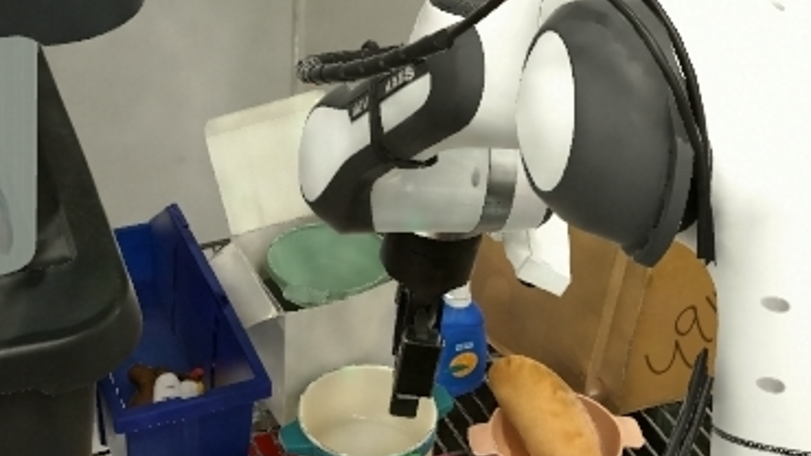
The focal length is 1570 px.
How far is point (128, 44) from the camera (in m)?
2.206
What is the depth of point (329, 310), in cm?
140.3
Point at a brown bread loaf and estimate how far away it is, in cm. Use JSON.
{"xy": [542, 430], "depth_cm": 137.7}
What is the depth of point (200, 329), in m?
1.455
